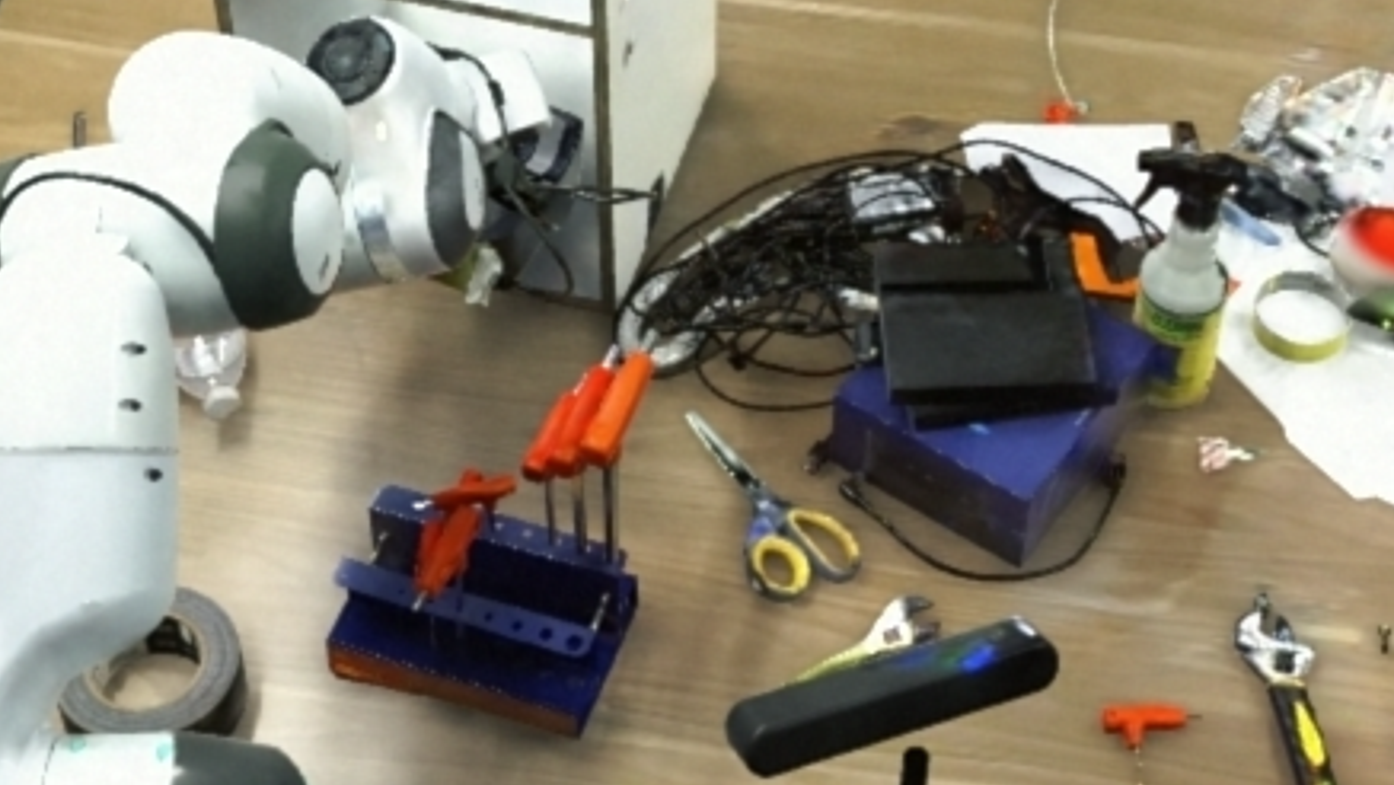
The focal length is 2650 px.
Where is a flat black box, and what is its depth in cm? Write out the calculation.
Position in the image: (974, 317)
Opposite edges: (880, 325), (1084, 318)
Size in pixels = √((1084 − 880)² + (325 − 318)²) = 204 px
True size ≈ 15.4 cm
Depth = focal length × true size ÷ size in pixels = 2650 × 15.4 ÷ 204 = 200.0 cm
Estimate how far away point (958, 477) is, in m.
1.95
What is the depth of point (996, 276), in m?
2.02
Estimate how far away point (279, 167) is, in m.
1.42
